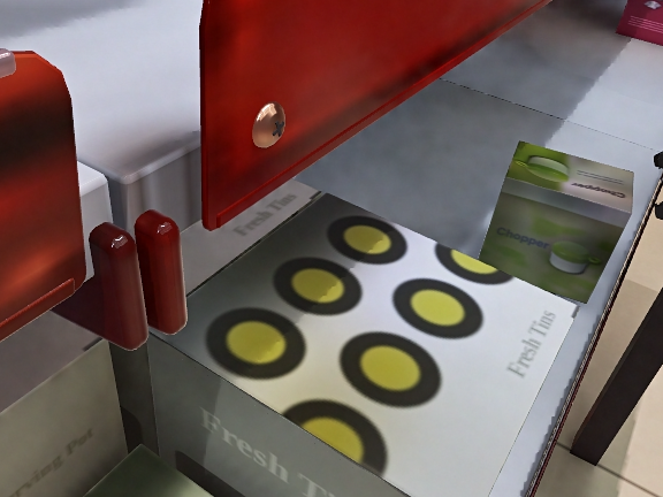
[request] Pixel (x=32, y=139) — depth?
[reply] About 8.6 cm
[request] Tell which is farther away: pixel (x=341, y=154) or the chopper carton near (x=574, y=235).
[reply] Pixel (x=341, y=154)
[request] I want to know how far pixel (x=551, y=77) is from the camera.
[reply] About 107.3 cm
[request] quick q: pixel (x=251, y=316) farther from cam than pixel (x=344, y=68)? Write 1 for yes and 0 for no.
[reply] 1
